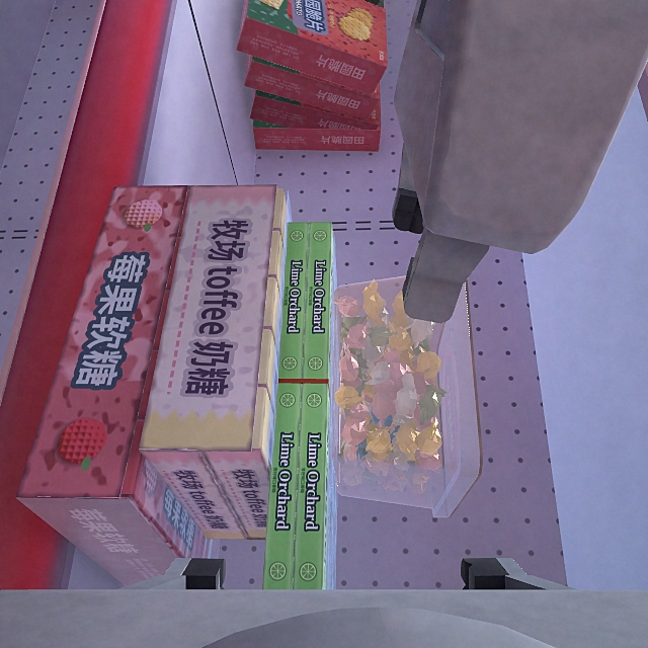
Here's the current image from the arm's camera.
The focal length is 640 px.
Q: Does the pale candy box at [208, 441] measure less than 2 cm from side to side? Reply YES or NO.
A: NO
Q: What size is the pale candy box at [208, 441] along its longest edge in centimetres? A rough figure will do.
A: 15 cm
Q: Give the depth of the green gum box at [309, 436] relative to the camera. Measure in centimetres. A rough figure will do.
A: 23 cm
